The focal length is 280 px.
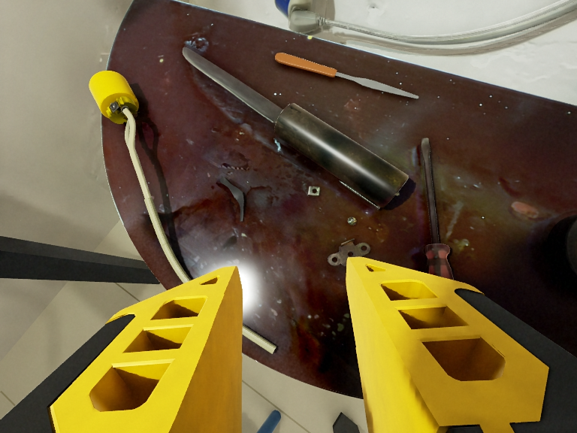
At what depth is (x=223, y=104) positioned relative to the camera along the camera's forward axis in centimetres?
26.1

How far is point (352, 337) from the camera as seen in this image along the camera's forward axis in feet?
0.667

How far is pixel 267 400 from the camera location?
2.363 ft

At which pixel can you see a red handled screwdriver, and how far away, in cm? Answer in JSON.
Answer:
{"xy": [433, 255], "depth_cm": 20.0}

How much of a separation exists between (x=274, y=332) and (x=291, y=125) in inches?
6.14

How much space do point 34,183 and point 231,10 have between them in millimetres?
560

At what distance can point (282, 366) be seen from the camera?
20.2 cm

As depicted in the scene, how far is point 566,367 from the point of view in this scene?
0.042m

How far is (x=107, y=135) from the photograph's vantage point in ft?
0.866

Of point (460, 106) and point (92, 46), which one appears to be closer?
point (460, 106)

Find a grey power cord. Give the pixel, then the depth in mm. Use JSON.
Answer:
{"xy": [311, 21], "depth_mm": 426}

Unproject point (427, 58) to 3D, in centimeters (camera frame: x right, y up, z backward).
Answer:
(22.1, 25.3, -45.3)

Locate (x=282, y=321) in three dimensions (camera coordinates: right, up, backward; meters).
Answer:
(-0.004, -0.078, -0.210)

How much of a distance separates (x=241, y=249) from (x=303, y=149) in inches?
3.64

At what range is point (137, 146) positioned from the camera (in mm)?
258

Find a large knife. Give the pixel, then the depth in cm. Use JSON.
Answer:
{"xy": [390, 179], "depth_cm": 19.9}

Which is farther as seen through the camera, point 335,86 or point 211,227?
point 335,86

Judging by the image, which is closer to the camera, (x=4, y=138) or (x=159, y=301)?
(x=159, y=301)

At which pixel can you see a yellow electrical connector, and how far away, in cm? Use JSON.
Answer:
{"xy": [101, 83], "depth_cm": 24.0}

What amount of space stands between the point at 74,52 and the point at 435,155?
25.70 inches

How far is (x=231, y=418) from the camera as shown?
0.069 m
